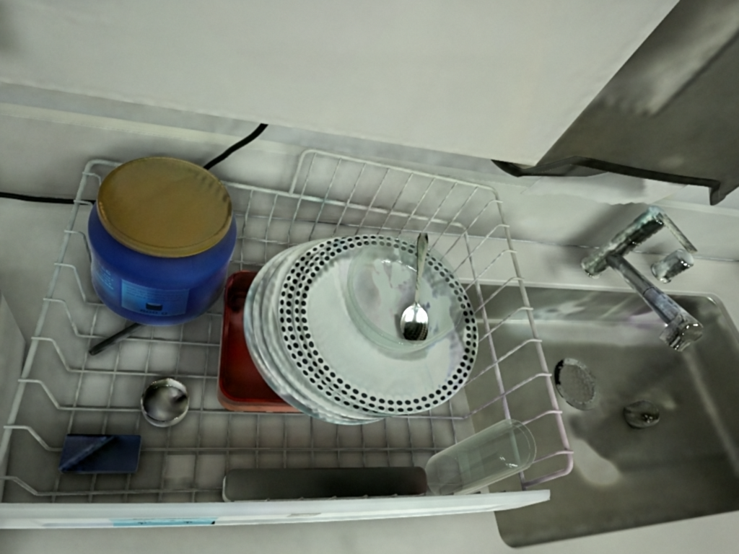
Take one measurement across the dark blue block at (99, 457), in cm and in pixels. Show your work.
Physical size ≈ 4.0 cm
Edge pixels: (99, 434), (99, 473)
Size in the image = 473 − 434 = 39 px
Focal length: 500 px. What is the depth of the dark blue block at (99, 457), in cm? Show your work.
Depth = focal length × physical size / size in the image = 500 × 4.0 / 39 = 51.3 cm
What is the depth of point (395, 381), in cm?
64.2
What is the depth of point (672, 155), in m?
0.501
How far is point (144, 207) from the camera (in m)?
0.558
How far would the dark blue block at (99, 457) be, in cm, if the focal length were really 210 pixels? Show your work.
Depth = focal length × physical size / size in the image = 210 × 4.0 / 39 = 21.5 cm
